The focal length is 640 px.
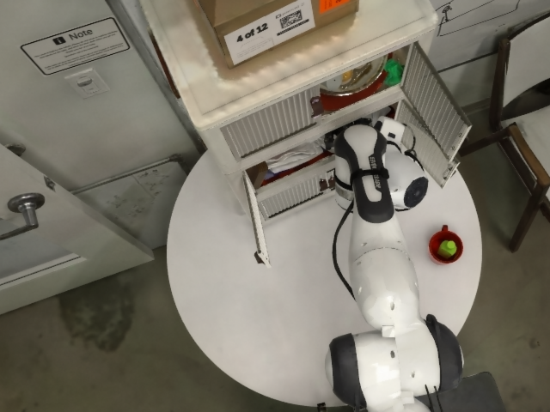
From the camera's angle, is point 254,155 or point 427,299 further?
point 427,299

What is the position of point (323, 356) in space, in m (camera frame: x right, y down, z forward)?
(0.136, 0.421, 1.793)

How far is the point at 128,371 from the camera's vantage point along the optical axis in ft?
8.418

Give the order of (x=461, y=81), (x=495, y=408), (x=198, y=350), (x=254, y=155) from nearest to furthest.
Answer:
(x=254, y=155) < (x=495, y=408) < (x=461, y=81) < (x=198, y=350)

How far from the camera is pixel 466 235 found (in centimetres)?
183.8

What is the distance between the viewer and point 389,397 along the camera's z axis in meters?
0.978

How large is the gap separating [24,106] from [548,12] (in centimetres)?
157.5

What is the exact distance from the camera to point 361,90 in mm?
1312

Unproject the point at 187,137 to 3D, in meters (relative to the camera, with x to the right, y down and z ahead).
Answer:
(-0.276, -0.217, 2.052)

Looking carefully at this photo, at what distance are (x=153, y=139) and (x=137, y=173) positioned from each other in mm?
214

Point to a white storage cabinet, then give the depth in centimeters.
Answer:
(421, 84), 122.1 centimeters

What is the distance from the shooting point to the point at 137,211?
2373mm

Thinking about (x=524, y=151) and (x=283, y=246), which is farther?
(x=524, y=151)

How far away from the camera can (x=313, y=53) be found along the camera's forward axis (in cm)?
112.9

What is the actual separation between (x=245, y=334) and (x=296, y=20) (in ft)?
3.345

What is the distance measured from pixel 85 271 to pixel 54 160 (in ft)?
2.316

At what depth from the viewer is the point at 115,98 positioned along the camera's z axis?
1687 mm

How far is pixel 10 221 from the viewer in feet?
5.945
